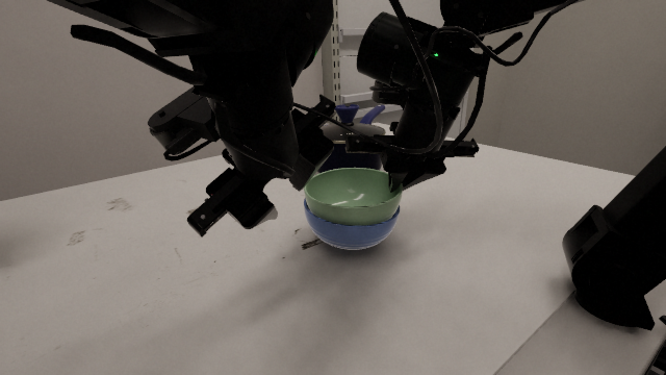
Euclidean distance the blue bowl at (355,238) to the green bowl at (324,199) (inches): 4.2
camera-to-blue bowl at (355,238) distance (inches): 15.8
the green bowl at (324,199) z distance from camera (inches): 19.3
